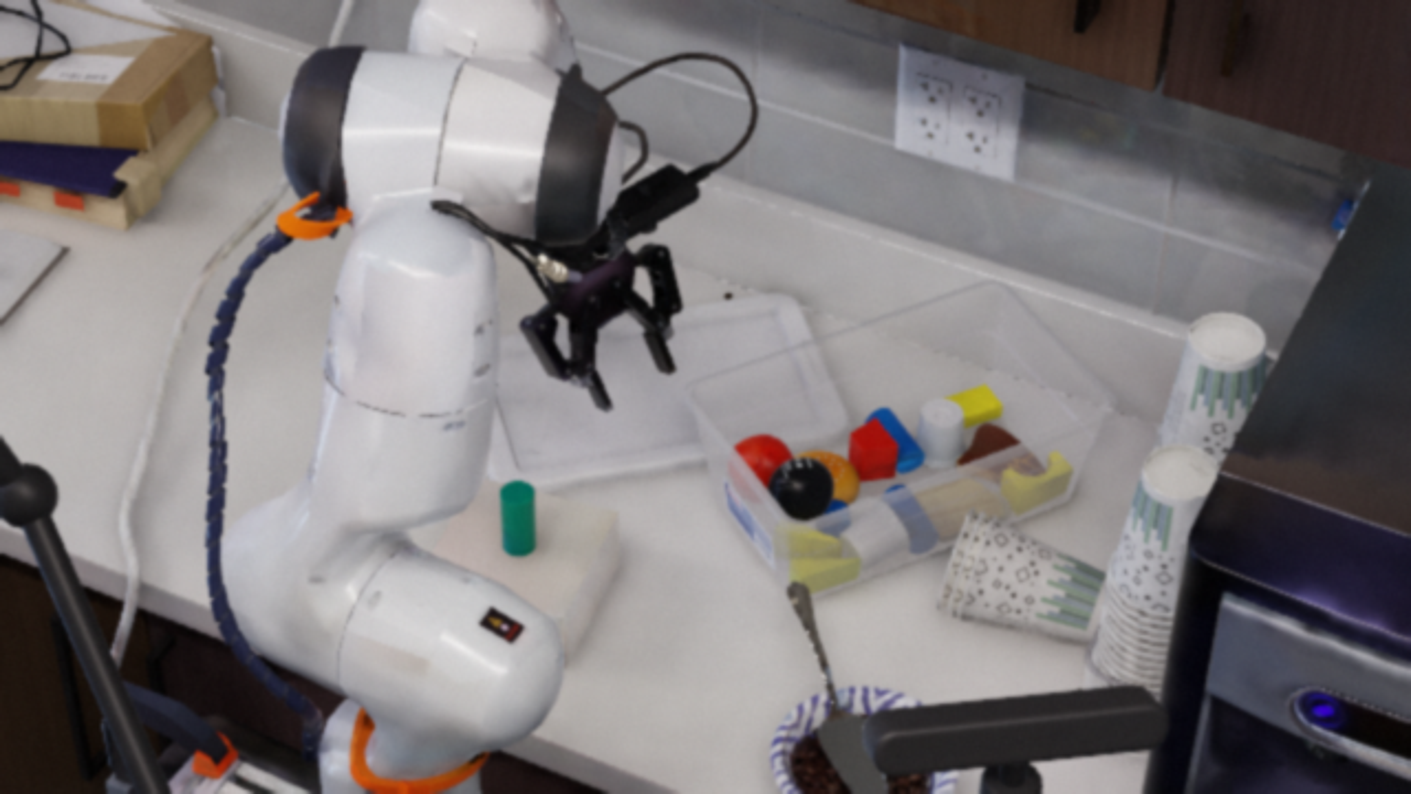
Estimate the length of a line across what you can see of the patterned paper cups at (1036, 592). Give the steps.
Real size ≈ 7.2 cm
Edge pixels: (1024, 628), (1053, 547)
Apparent size = √((1053 - 1024)² + (628 - 547)²) = 86 px
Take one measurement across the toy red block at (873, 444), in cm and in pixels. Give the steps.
Real size ≈ 5.4 cm
Edge pixels: (873, 419), (873, 480)
Apparent size = 480 - 419 = 61 px
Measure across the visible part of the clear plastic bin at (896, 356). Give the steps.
Real size ≈ 34.6 cm
Edge pixels: (717, 502), (1092, 372)
Apparent size = √((1092 - 717)² + (502 - 372)²) = 397 px
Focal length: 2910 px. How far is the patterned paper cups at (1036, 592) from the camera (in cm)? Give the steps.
Depth = focal length × real size / apparent size = 2910 × 7.2 / 86 = 243.6 cm
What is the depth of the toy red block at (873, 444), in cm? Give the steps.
Depth = focal length × real size / apparent size = 2910 × 5.4 / 61 = 257.6 cm
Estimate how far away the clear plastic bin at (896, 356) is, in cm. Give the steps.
Depth = focal length × real size / apparent size = 2910 × 34.6 / 397 = 253.6 cm
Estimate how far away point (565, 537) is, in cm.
245.0
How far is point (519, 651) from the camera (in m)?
1.87
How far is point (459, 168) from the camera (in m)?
1.80
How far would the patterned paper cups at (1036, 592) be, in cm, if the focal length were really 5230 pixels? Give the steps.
Depth = focal length × real size / apparent size = 5230 × 7.2 / 86 = 437.9 cm
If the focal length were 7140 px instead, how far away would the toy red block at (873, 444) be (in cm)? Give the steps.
Depth = focal length × real size / apparent size = 7140 × 5.4 / 61 = 632.1 cm
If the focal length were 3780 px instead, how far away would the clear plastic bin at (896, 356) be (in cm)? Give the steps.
Depth = focal length × real size / apparent size = 3780 × 34.6 / 397 = 329.4 cm
